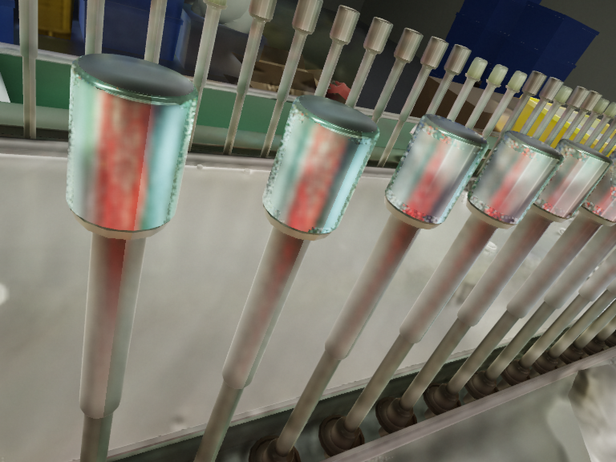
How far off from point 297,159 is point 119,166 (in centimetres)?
4.5

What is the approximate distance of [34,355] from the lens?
25.2cm

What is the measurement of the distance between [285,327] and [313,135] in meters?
0.250

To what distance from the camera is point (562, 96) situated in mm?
775

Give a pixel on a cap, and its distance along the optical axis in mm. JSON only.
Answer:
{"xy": [437, 184], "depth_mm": 149}

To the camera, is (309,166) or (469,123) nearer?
(309,166)

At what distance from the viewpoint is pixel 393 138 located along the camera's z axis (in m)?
0.642

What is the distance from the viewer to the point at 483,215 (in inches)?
7.32

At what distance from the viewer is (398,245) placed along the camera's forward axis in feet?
0.556

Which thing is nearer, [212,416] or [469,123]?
[212,416]

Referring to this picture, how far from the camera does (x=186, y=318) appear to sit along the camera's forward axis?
31.3 centimetres

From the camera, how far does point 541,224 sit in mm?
224

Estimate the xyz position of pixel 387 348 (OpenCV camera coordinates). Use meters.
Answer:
(0.066, 0.098, 0.357)

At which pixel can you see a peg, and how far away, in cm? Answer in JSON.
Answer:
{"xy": [103, 334], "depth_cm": 12.4}

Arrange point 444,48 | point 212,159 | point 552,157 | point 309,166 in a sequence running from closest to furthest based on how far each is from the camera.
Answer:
point 309,166, point 552,157, point 212,159, point 444,48

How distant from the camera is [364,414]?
26.6cm

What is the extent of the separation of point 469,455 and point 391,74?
0.450 metres

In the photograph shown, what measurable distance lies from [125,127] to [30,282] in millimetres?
265

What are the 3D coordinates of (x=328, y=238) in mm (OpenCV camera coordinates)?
(22, 8, 468)
